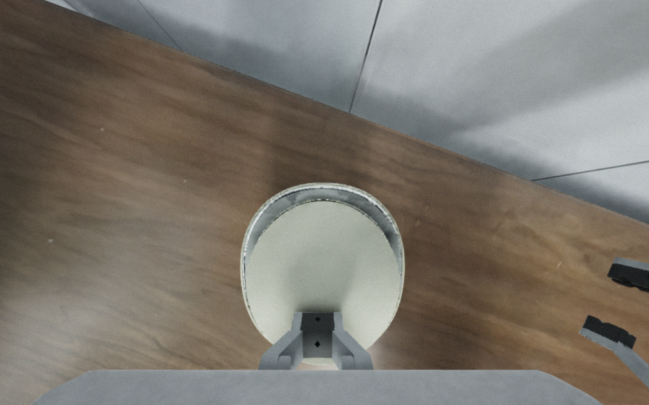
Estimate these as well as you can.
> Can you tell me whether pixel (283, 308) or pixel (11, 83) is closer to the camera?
Pixel (283, 308).
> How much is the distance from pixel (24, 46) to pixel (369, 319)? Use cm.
56.3 centimeters.
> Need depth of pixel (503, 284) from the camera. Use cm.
31.6 centimeters.
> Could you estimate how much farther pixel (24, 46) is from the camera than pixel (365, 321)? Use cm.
17.3 centimeters.
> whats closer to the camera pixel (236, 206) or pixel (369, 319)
Pixel (369, 319).
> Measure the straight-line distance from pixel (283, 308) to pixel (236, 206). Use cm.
20.2 centimeters.
